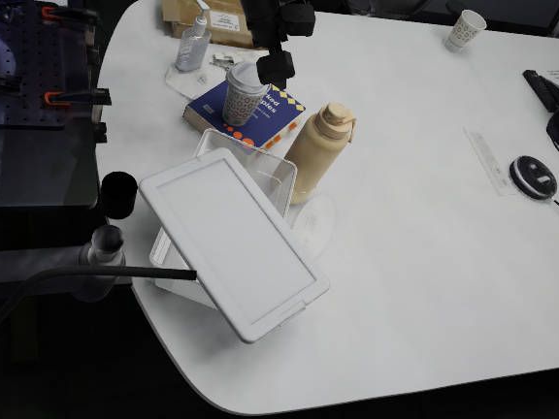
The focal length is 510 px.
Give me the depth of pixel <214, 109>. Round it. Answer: around 112 cm
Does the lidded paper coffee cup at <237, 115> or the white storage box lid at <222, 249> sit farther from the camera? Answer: the lidded paper coffee cup
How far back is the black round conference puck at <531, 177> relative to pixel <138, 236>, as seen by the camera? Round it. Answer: around 49 cm
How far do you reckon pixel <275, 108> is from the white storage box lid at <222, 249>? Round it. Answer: around 47 cm
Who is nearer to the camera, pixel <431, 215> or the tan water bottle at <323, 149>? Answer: the tan water bottle at <323, 149>
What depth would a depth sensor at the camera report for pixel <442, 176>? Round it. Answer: around 135 cm
